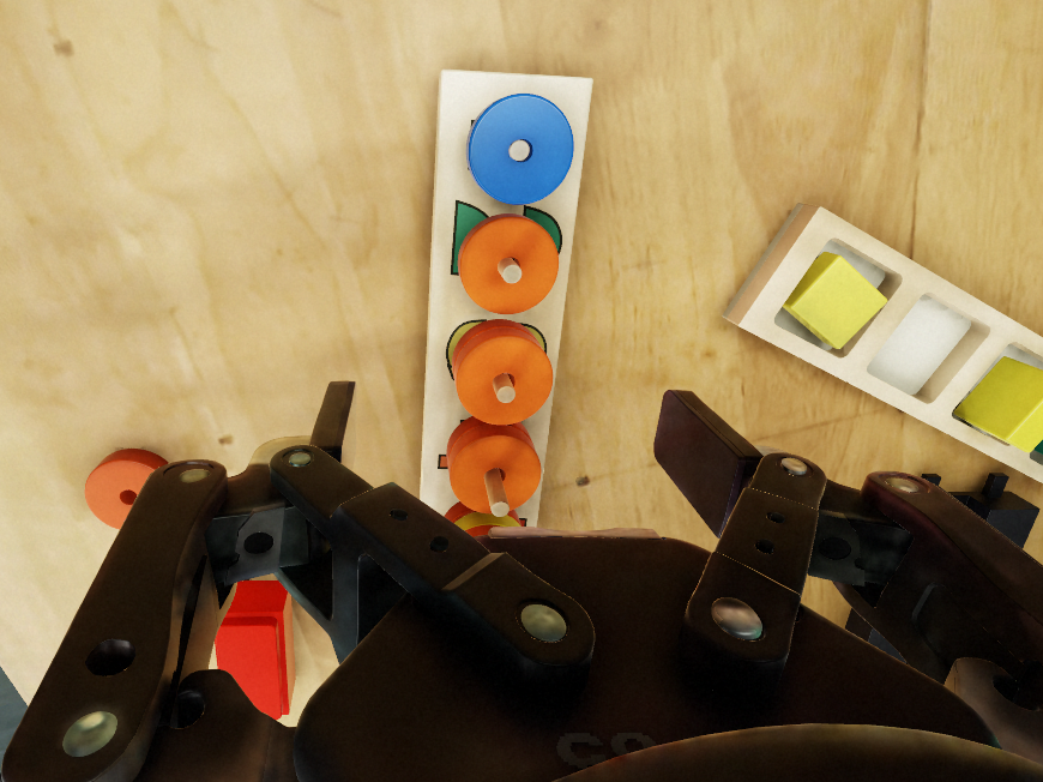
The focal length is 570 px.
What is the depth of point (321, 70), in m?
0.204
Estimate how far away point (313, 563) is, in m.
0.113
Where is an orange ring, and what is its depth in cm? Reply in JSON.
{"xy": [475, 264], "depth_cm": 20.8}
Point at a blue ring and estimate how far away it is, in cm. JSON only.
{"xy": [484, 145], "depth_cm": 19.5}
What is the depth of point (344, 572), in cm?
9.3
